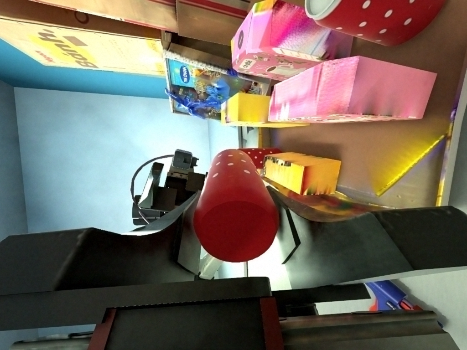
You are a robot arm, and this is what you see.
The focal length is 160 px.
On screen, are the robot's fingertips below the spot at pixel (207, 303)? No.
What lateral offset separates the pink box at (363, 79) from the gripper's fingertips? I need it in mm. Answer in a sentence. In the left-right direction, the pink box at (363, 79) is displaced from the claw by 116 mm right.
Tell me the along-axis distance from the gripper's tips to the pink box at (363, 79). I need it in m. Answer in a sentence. In the pointing direction, the distance still to close between the jaws and the pink box at (363, 79) is 0.060 m.
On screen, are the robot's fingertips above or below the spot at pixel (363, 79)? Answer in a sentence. The robot's fingertips appear below the spot at pixel (363, 79) in the photo.
